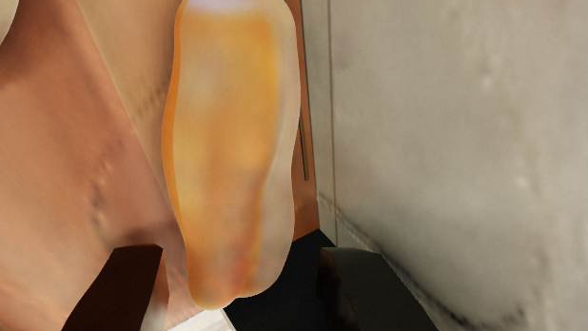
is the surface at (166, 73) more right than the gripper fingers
No.

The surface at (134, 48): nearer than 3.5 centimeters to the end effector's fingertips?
No.

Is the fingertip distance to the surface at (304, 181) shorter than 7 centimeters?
Yes.

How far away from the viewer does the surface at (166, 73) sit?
10.5 centimeters.

